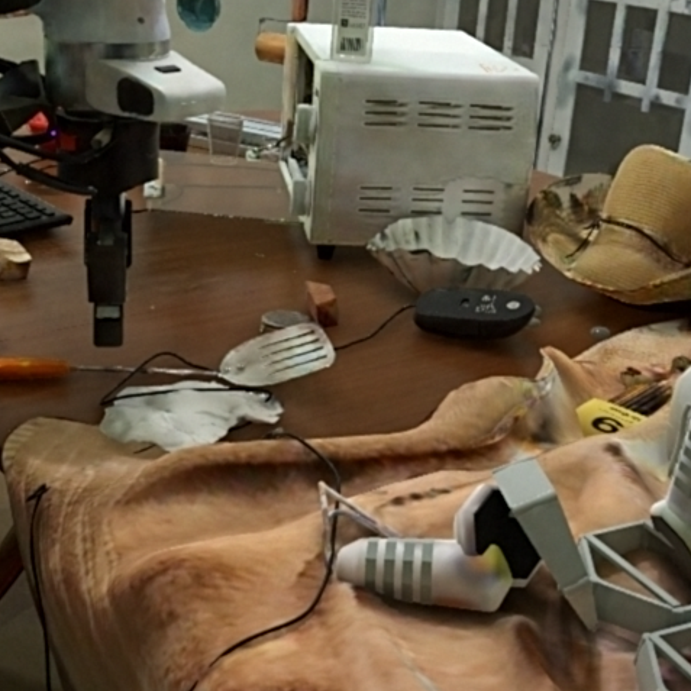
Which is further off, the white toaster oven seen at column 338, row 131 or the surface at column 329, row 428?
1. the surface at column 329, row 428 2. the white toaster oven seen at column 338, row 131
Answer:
2. the white toaster oven seen at column 338, row 131
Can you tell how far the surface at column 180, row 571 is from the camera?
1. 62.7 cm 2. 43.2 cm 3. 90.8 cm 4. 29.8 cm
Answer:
1. 62.7 cm
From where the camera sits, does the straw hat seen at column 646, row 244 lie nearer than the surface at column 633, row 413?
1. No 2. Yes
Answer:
1. No
